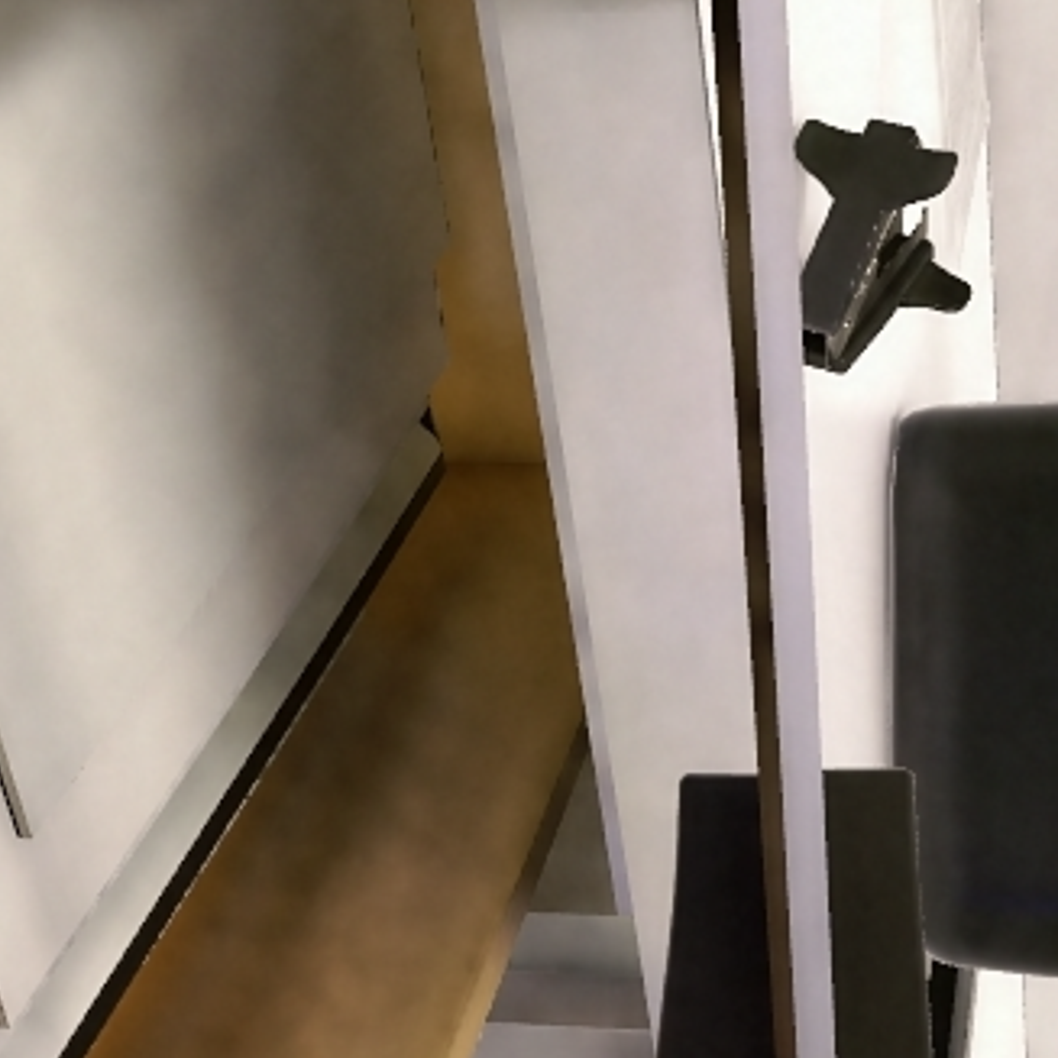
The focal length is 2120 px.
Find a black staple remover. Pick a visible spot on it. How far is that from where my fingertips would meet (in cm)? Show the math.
Where the fingertips would meet: pixel (799, 890), depth ≈ 14.9 cm
Black staple remover: pixel (852, 276), depth ≈ 46.2 cm
Ahead = object depth − fingertip depth = 46.2 − 14.9 = 31.3 cm
Right of the fingertips ≈ 1.0 cm
Down from the fingertips ≈ -5.6 cm
Total distance = √(ahead² + right² + down²) = √(31.3² + 1.0² + (-5.6)²) = 31.8 cm
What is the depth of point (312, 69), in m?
0.536
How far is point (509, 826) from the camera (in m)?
0.535
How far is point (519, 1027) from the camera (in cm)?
53.9
